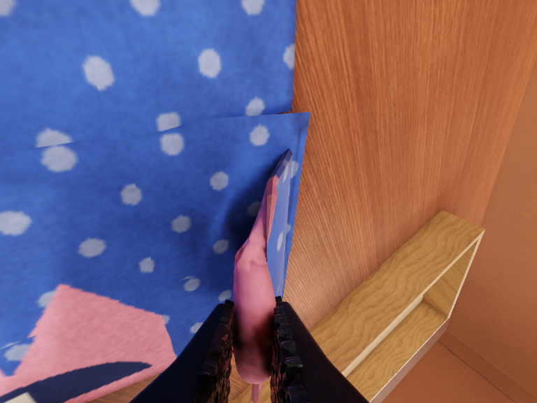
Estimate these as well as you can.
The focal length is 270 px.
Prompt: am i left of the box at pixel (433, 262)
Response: yes

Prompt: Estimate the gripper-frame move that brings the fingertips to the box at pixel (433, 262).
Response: 6.9 inches to the right, 3.3 inches down, 6.3 inches forward

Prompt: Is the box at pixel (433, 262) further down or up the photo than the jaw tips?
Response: up

